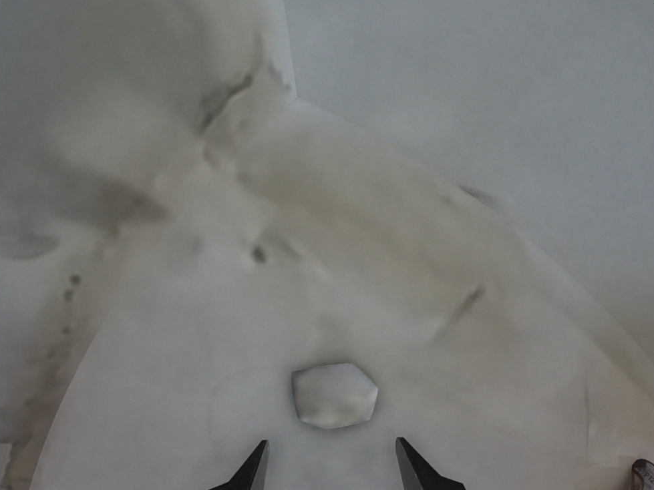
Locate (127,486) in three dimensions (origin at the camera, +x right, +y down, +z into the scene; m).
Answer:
(-0.113, 0.138, 0.091)

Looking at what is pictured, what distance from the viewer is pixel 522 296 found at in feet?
0.41

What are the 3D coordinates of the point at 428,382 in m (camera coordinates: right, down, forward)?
(0.046, 0.062, 0.114)

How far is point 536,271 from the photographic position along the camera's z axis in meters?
0.13

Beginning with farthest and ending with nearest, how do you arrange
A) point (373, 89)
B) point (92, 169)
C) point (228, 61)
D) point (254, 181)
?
point (254, 181) → point (373, 89) → point (228, 61) → point (92, 169)

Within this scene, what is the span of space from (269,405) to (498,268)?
130mm

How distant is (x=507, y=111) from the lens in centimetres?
8.5

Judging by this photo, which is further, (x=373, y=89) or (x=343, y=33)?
(x=373, y=89)

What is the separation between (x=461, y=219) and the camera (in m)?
0.14

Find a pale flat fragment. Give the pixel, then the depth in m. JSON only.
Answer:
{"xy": [318, 398], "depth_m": 0.107}

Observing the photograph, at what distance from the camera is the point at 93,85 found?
5.7 centimetres

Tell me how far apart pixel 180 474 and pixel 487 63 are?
223 millimetres

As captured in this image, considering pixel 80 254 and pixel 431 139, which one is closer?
pixel 80 254

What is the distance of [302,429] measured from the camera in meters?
0.11

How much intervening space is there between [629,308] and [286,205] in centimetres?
21.9

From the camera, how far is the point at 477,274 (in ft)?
0.42

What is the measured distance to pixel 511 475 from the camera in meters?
0.10

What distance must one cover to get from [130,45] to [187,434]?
16.2cm
